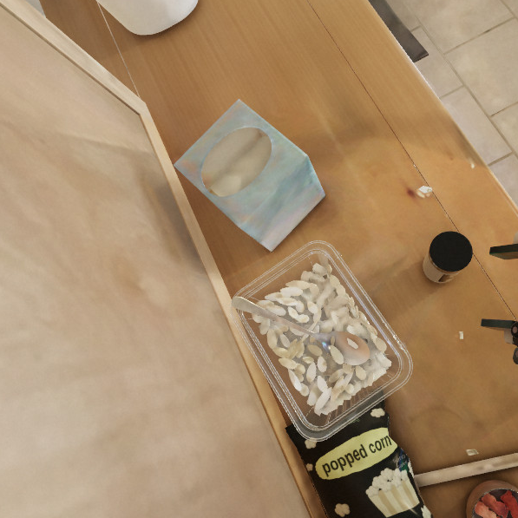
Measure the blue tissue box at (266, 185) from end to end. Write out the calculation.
True size ~ 16.3 cm
Opposite edges: (208, 130), (302, 219)
Size in pixels = sqrt((302 - 208)**2 + (219 - 130)**2) = 129 px
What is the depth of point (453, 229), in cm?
54.3
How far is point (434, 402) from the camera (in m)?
0.50
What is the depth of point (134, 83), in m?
0.68
